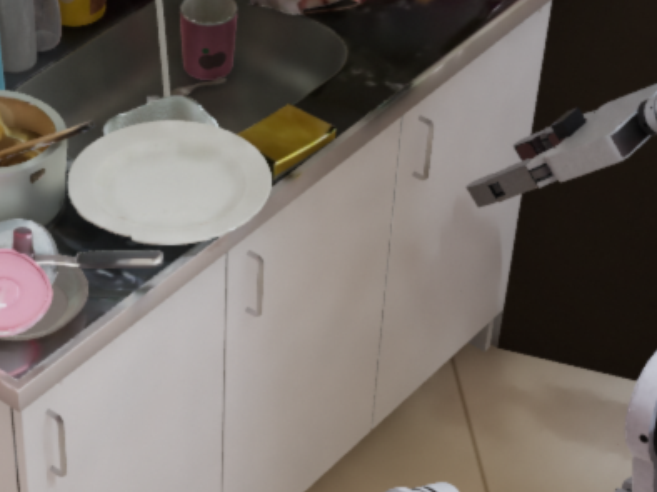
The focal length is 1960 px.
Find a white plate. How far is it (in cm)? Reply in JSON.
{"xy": [127, 172], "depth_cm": 248.7}
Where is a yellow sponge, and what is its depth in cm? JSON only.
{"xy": [289, 129], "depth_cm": 255.1}
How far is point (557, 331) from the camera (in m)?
3.429
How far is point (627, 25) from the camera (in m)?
2.970
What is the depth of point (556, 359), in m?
3.475
